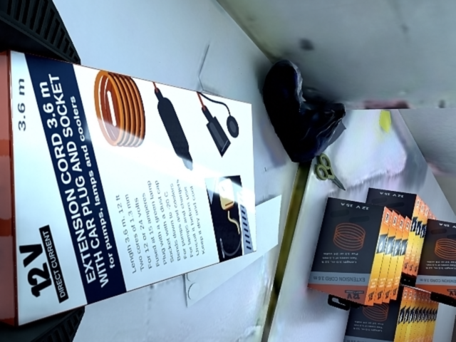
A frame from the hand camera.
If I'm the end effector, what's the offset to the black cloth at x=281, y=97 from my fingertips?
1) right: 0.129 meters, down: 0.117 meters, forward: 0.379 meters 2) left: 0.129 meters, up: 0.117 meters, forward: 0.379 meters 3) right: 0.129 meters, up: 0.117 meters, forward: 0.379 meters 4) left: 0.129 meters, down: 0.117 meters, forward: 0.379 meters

3

